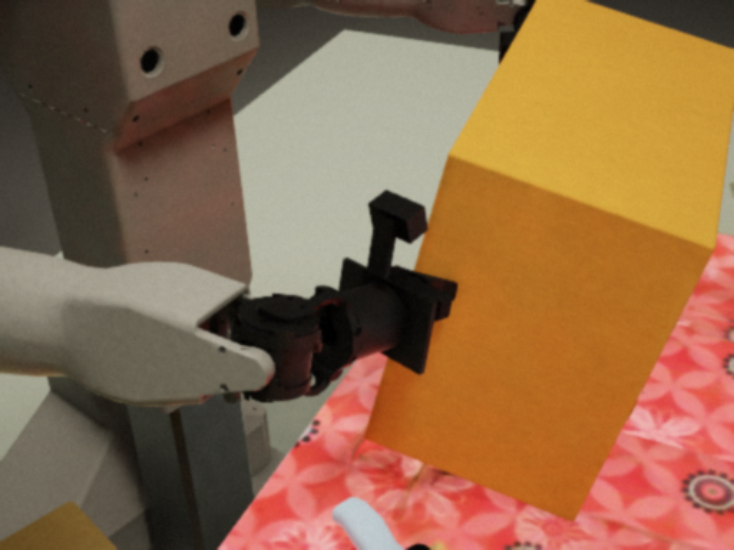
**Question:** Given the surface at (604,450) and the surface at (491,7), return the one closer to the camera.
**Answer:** The surface at (604,450)

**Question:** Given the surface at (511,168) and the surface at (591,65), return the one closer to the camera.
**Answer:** The surface at (511,168)

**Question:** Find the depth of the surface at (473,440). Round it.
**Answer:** 1.06 m

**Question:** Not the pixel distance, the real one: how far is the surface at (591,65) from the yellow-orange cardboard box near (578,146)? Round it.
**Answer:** 0.17 m

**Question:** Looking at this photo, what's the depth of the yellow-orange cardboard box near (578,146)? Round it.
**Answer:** 0.94 m

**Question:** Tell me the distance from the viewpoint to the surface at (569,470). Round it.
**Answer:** 1.04 m

